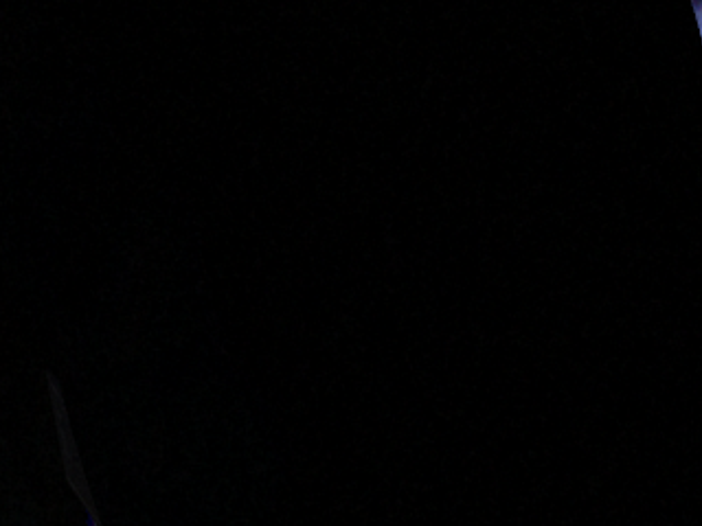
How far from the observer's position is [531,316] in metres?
0.083

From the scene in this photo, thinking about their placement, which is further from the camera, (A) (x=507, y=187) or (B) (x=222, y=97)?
(B) (x=222, y=97)

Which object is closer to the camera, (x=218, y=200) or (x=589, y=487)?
(x=589, y=487)

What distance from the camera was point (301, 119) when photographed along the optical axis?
0.355ft

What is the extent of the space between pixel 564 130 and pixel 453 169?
0.016 meters

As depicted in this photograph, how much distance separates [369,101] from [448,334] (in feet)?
0.123

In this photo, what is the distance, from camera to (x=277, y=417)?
0.317 ft

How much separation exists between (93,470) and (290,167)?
7.5 cm

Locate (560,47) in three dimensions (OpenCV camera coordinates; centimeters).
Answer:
(2.8, -2.9, 8.2)

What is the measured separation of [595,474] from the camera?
0.258ft

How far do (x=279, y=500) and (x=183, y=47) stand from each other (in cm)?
7.7

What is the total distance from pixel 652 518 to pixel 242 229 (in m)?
0.075

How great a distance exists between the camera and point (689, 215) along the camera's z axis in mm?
77

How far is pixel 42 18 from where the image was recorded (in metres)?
0.111

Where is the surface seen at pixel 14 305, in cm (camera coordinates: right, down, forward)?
(-48.1, 5.2, 86.6)

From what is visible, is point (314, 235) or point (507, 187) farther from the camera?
point (314, 235)

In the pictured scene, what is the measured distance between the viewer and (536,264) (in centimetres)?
8.3

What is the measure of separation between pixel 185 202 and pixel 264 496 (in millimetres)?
50

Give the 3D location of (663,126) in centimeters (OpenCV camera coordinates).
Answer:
(4.0, -1.9, 7.9)

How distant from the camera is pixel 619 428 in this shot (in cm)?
7.8

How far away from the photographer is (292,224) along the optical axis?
0.106 meters
